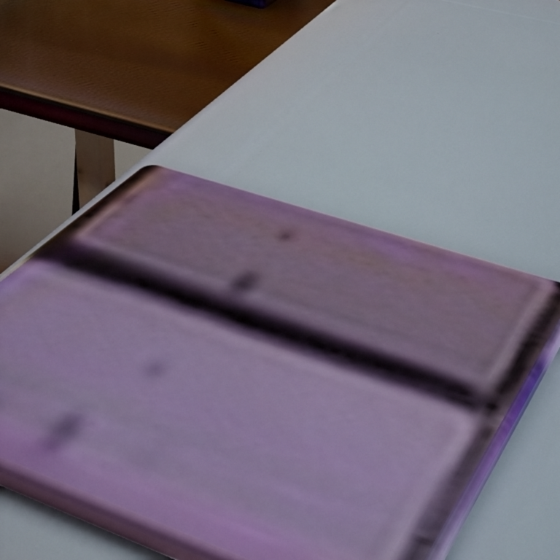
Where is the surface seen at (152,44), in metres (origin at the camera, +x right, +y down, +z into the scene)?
(-0.131, -0.240, 1.262)

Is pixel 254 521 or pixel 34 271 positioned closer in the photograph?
pixel 254 521

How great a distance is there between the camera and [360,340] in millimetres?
366

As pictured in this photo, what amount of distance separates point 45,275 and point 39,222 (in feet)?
6.52

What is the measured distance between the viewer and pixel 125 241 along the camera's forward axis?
406 millimetres

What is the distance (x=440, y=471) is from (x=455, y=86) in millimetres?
252

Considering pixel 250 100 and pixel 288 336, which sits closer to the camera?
pixel 288 336

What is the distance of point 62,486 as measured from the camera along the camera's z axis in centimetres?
31.1

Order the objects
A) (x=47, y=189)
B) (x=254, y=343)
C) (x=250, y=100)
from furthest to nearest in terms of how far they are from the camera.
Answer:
1. (x=47, y=189)
2. (x=250, y=100)
3. (x=254, y=343)

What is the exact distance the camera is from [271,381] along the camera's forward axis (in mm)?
348

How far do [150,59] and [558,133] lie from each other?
0.79 m

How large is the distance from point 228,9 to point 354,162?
0.92 m

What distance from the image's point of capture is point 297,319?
373 millimetres

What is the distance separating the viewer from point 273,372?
1.155ft

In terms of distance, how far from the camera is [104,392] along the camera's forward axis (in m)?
0.34

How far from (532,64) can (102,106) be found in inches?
25.78

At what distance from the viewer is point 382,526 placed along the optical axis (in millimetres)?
304

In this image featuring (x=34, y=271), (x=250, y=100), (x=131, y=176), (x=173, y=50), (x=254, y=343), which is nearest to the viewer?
(x=254, y=343)

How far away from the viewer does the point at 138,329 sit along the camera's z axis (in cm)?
36.6

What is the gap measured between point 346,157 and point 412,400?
155 mm

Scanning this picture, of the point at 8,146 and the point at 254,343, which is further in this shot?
the point at 8,146

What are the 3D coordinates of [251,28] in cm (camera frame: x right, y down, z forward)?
(-3.0, -26.5, 130.5)

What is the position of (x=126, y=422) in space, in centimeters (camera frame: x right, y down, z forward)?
(-4.1, 3.8, 33.2)
